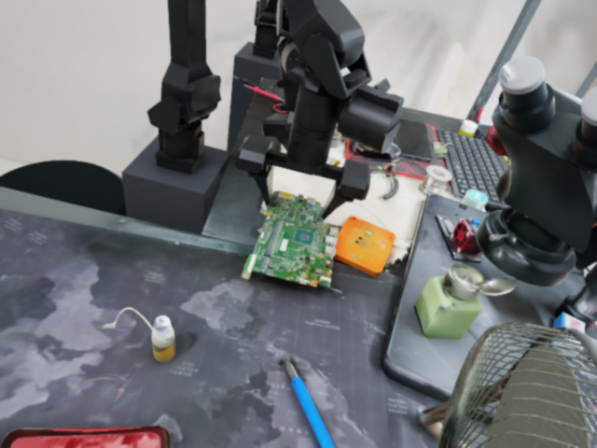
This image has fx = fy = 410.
The green liquid dispenser bottle at (441,318) and the electric fan at (520,419) sit about 18.7 centimeters from each other.
From the look of it, the small amber bottle at (164,353) is 42.9 centimeters from the camera.
Measured from the camera, the green liquid dispenser bottle at (441,318) is 47.8 centimeters away.
The green circuit board at (282,255) and the red fan at (456,230) are 28.6 centimeters apart.
The range from the camera to the green circuit board at (282,255) is 55.3 centimeters.
Going straight from the small amber bottle at (164,353) to point (283,235) covers 22.6 centimeters.
